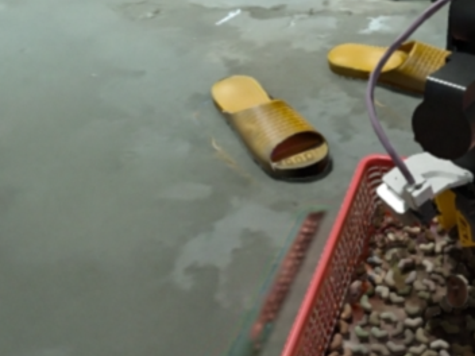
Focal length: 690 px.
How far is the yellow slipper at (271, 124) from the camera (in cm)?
95.3
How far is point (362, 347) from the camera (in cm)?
65.8
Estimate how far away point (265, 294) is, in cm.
75.3
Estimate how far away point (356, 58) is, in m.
1.11
